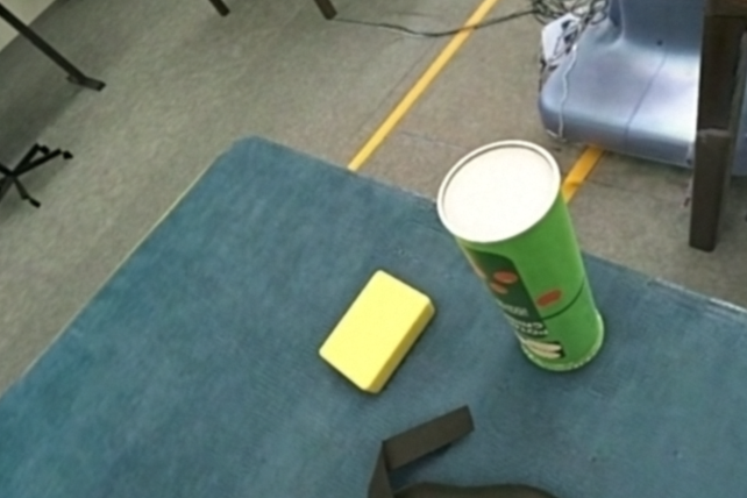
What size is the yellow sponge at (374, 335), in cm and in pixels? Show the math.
Actual span ≈ 10.3 cm
Edge pixels: (346, 375), (409, 287)
Span in the image = sqrt((409 - 346)^2 + (375 - 287)^2) = 108 px
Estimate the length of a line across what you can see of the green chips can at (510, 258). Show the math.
Actual span ≈ 6.3 cm
Edge pixels: (474, 268), (575, 241)
Span in the image = sqrt((575 - 474)^2 + (268 - 241)^2) = 105 px
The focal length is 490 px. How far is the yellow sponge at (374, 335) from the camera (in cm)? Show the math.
Depth = focal length * actual span / span in the image = 490 * 10.3 / 108 = 46.7 cm
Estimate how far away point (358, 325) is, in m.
0.481
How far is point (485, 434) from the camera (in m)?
0.405
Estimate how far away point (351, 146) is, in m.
1.962
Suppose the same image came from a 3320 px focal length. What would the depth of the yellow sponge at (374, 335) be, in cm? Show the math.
Depth = focal length * actual span / span in the image = 3320 * 10.3 / 108 = 316.6 cm
